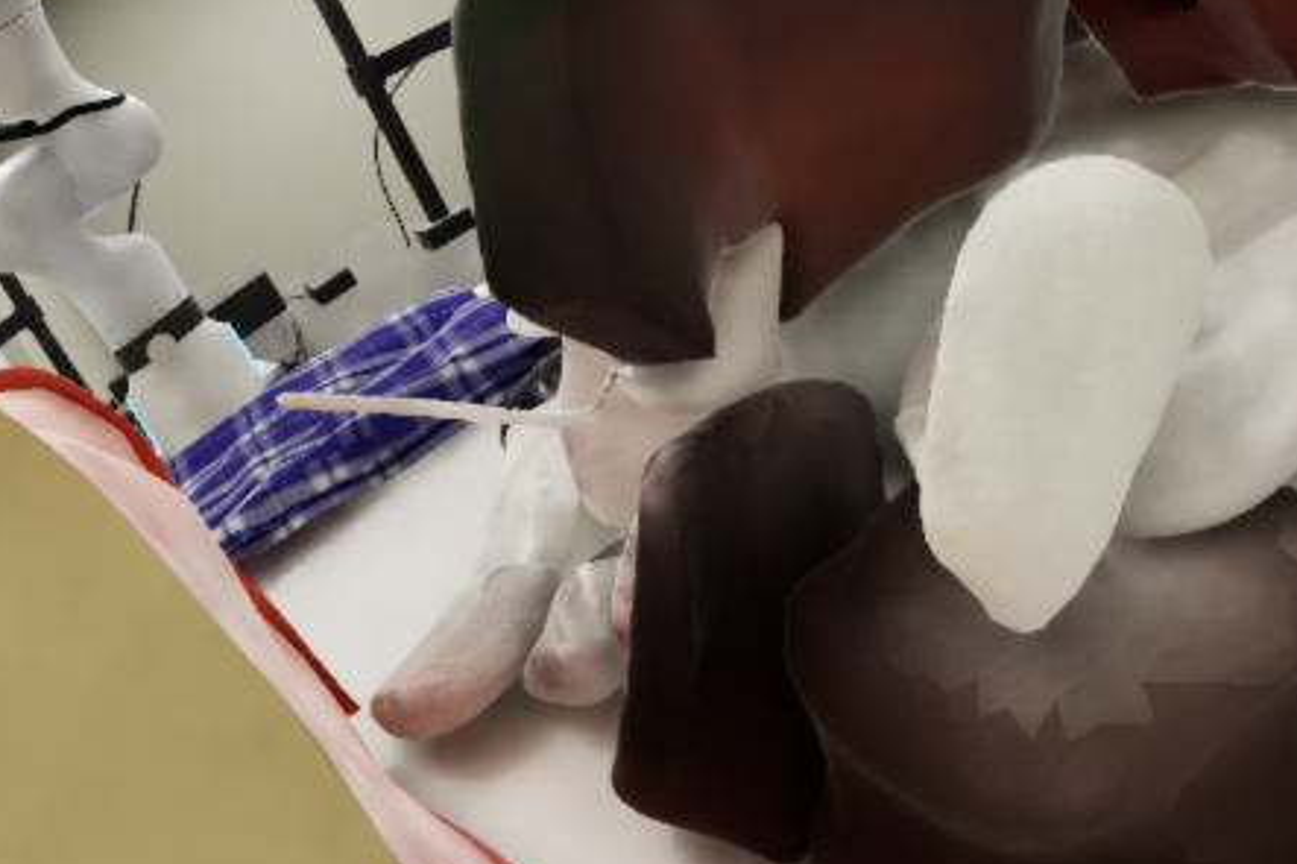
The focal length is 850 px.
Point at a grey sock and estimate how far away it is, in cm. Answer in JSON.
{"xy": [469, 660], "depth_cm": 27.4}
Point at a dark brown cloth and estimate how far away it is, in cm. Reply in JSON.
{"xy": [1195, 751], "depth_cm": 10.4}
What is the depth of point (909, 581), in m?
0.143
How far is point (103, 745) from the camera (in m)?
0.102
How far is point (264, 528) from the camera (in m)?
0.454
